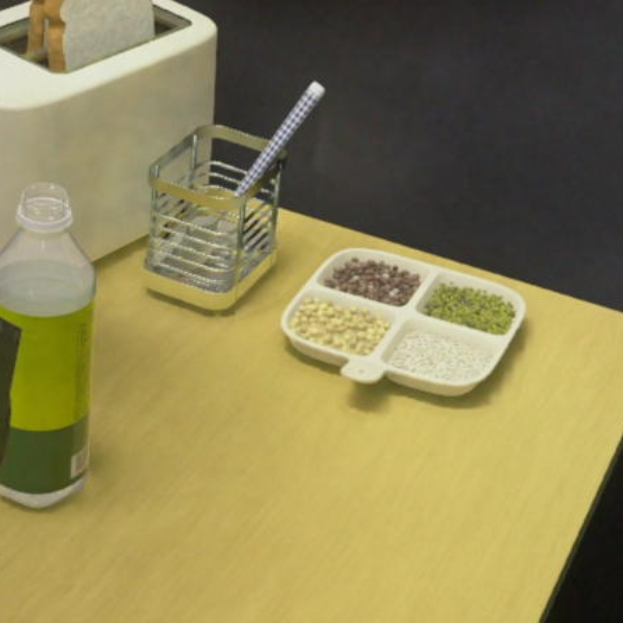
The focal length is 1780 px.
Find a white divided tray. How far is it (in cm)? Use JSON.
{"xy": [448, 321], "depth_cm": 132.9}
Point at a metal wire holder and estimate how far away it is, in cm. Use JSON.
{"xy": [200, 286], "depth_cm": 133.5}
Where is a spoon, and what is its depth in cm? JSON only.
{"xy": [269, 156], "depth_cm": 133.2}
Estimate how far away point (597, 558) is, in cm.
166.0
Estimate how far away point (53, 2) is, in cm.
127.4
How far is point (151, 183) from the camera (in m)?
1.280
